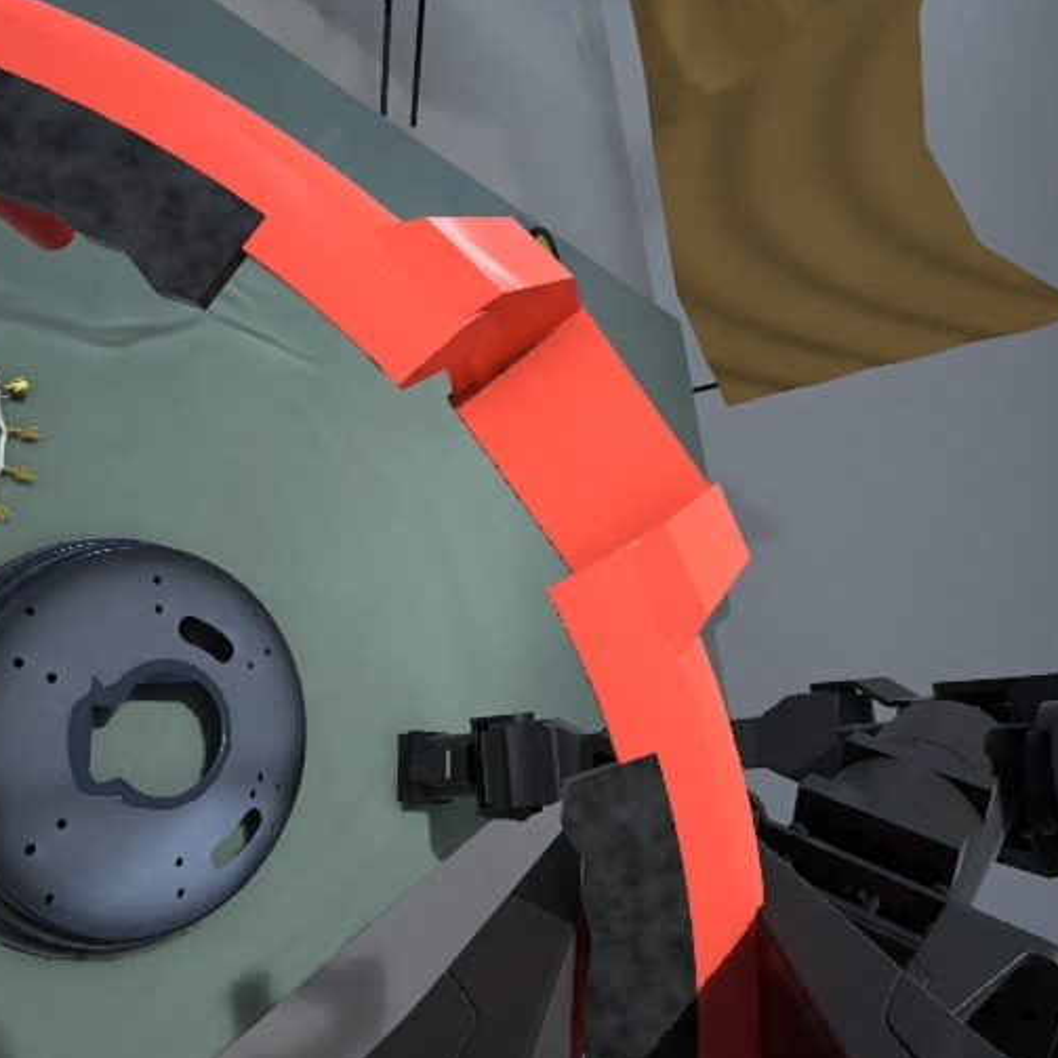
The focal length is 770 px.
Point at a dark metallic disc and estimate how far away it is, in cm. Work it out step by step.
Pixel: (118, 829)
Endpoints: (121, 538), (121, 952)
Apparent size = 952 - 538 = 414 px
True size ≈ 22.6 cm
Depth = focal length * true size / apparent size = 770 * 22.6 / 414 = 42.0 cm
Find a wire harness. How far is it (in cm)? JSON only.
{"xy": [24, 472], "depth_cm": 42.4}
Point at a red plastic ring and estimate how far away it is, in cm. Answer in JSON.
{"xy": [486, 316], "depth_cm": 8.2}
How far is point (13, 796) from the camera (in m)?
0.372
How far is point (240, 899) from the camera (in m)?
0.519
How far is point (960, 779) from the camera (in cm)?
25.1
